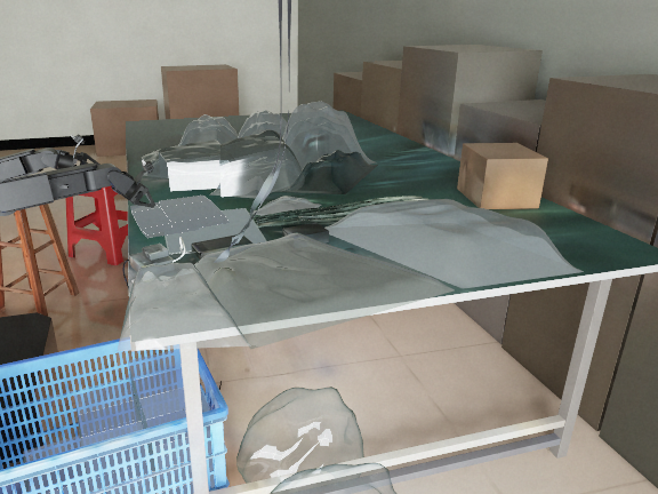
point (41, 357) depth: 1.6 m
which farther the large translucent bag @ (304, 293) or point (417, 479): Point (417, 479)
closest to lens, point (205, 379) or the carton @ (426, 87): Point (205, 379)
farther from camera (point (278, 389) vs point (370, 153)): Point (370, 153)
